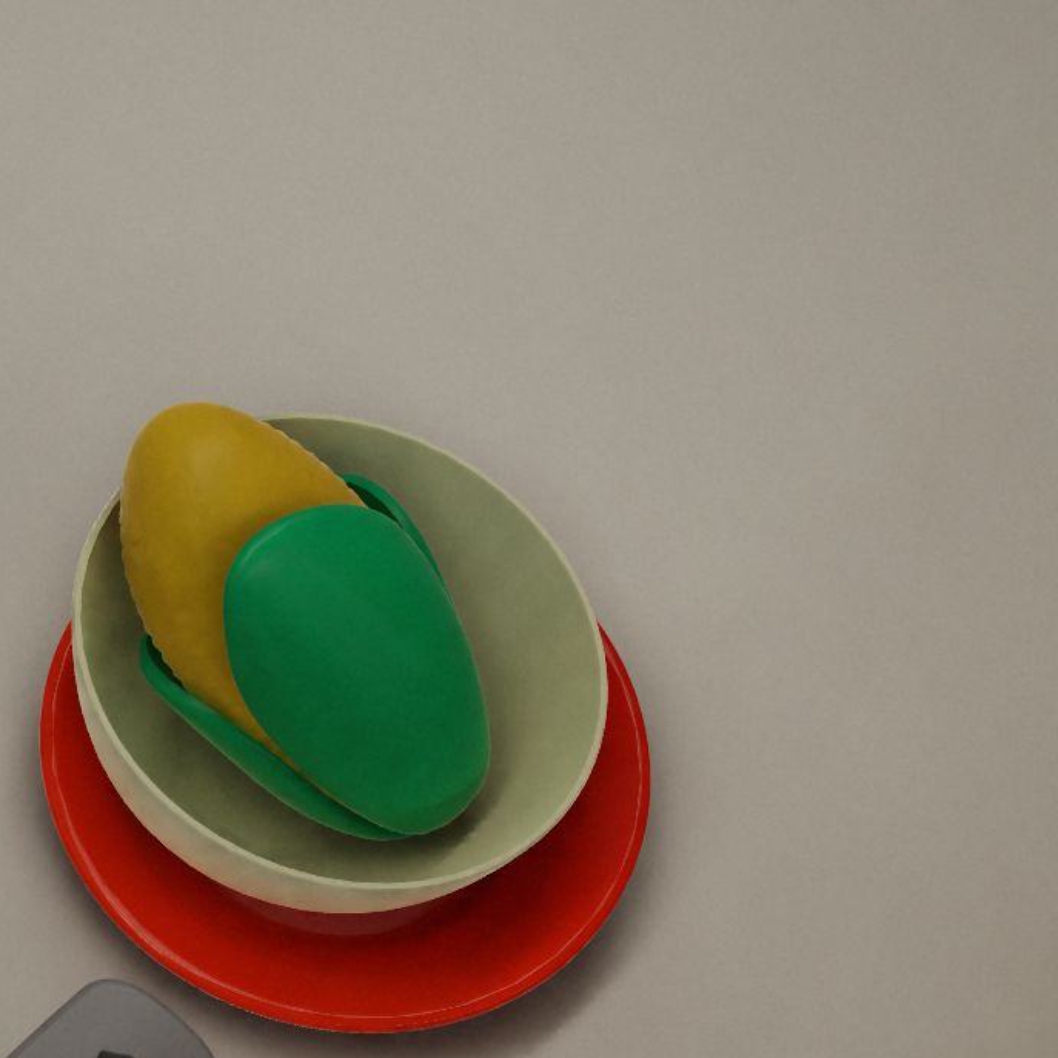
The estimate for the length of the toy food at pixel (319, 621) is 72 millimeters.
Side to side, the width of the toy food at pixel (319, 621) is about 46 millimeters.
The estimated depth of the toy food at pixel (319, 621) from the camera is 864 millimeters.
